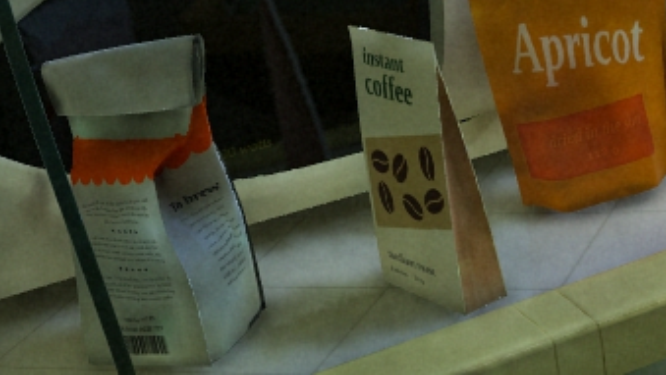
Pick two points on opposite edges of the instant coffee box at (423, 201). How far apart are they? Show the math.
Real size ~ 16.4 cm
Opposite edges: (381, 31), (451, 309)
Size in the image = sqrt((451 - 381)**2 + (309 - 31)**2) = 287 px
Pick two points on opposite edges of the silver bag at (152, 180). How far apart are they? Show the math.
Real size ~ 18.5 cm
Opposite edges: (120, 47), (197, 366)
Size in the image = sqrt((197 - 120)**2 + (366 - 47)**2) = 328 px
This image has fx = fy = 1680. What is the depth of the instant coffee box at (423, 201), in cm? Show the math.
Depth = focal length * real size / size in the image = 1680 * 16.4 / 287 = 96.0 cm
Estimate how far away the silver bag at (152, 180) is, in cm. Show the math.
Depth = focal length * real size / size in the image = 1680 * 18.5 / 328 = 94.8 cm
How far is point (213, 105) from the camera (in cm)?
106.9
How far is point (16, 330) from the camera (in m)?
1.05
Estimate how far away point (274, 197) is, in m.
1.09
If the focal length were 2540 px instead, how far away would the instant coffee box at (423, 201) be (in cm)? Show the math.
Depth = focal length * real size / size in the image = 2540 * 16.4 / 287 = 145.1 cm
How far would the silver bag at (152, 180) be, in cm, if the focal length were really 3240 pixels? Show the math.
Depth = focal length * real size / size in the image = 3240 * 18.5 / 328 = 182.7 cm
